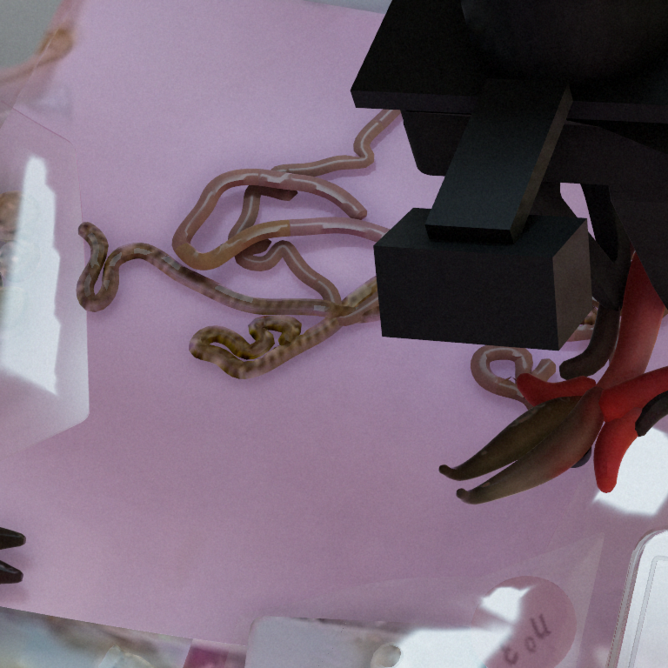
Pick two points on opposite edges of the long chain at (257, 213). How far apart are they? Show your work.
Real size ≈ 5.5 cm
Edge pixels: (178, 227), (354, 197)
Apparent size = sqrt((354 - 178)^2 + (227 - 197)^2) = 179 px
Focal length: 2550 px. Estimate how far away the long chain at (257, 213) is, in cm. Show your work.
Depth = focal length * real size / apparent size = 2550 * 5.5 / 179 = 78.4 cm
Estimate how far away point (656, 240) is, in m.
0.643
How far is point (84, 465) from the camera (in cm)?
76.0
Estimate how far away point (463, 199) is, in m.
0.565
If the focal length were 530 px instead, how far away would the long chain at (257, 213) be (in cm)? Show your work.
Depth = focal length * real size / apparent size = 530 * 5.5 / 179 = 16.3 cm
